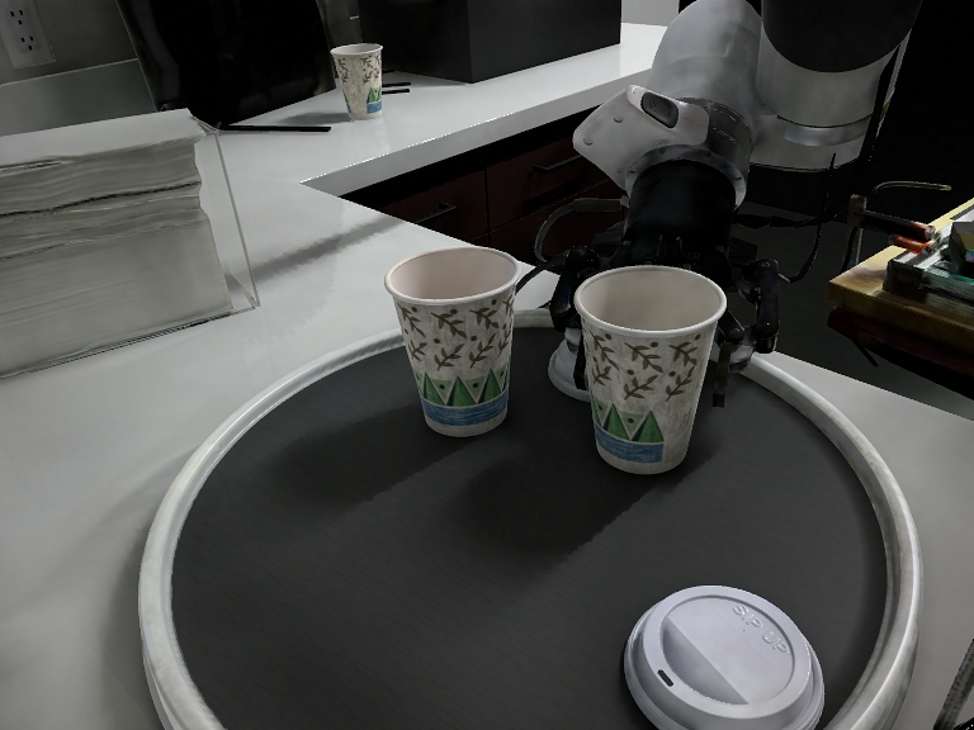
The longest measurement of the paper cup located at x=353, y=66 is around 13.5 cm.
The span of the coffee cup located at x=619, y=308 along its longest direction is 13.1 cm.
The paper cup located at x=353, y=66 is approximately 7.2 cm in width.
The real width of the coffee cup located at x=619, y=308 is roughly 7.3 cm.
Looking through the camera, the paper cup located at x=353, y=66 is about 132.4 cm away.
